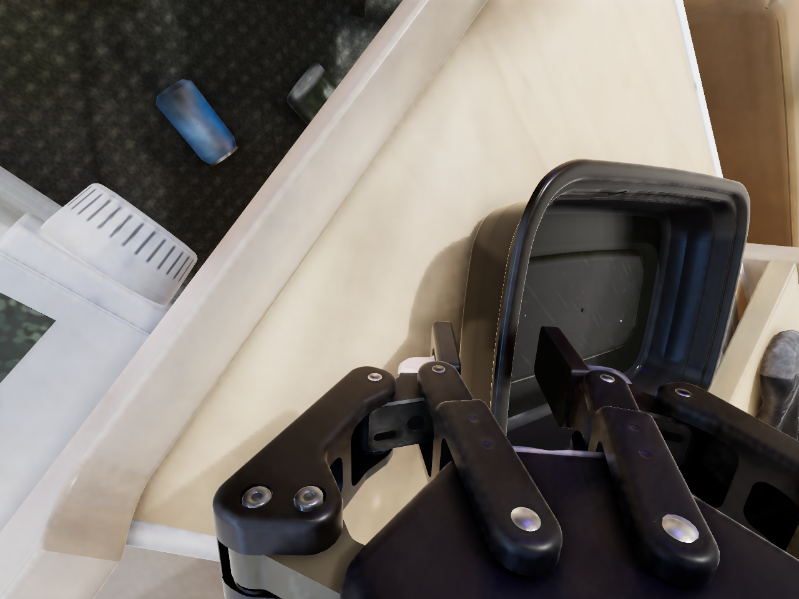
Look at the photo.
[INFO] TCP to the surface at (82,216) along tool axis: 0.032 m
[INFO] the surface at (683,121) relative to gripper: 0.136 m to the right, then 0.088 m up, then 0.147 m forward
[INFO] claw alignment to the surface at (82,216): 0.183 m to the left, then 0.044 m up
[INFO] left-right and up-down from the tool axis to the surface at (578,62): 0.043 m to the right, then 0.111 m up
